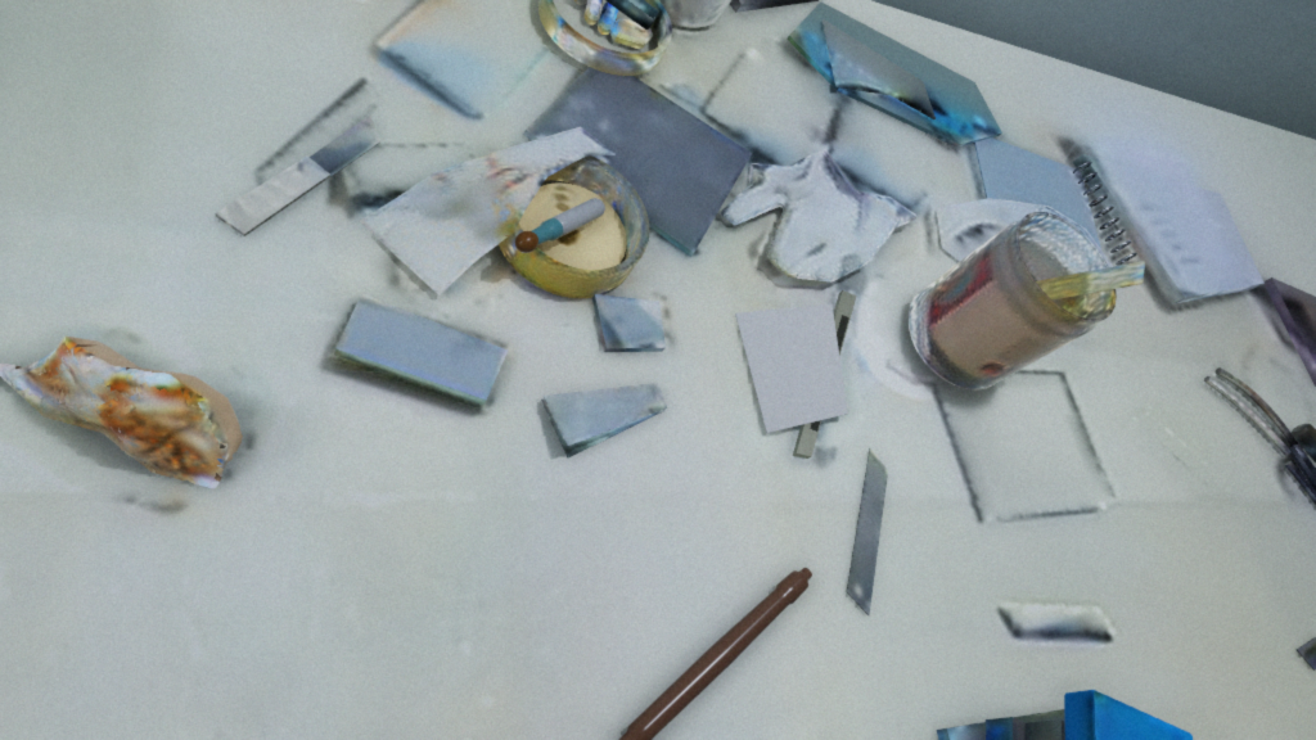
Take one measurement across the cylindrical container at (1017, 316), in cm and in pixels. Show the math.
True span: about 7.9 cm
Endpoints: (978, 248), (1041, 358)
Span in pixels = sqrt((1041 - 978)^2 + (358 - 248)^2) = 127 px
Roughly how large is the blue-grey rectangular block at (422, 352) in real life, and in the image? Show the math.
True span: about 7.5 cm
Endpoints: (348, 323), (494, 381)
Span in pixels = sqrt((494 - 348)^2 + (381 - 323)^2) = 157 px
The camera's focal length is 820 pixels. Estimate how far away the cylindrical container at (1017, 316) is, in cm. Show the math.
Depth = focal length * true span / span in pixels = 820 * 7.9 / 127 = 51.0 cm
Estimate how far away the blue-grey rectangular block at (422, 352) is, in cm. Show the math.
Depth = focal length * true span / span in pixels = 820 * 7.5 / 157 = 39.2 cm
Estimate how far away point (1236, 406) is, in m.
0.683
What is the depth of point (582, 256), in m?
0.472
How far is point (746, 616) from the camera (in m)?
0.414
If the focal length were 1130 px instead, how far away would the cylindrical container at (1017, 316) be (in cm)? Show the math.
Depth = focal length * true span / span in pixels = 1130 * 7.9 / 127 = 70.3 cm
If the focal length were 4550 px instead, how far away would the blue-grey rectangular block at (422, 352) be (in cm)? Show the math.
Depth = focal length * true span / span in pixels = 4550 * 7.5 / 157 = 217.4 cm
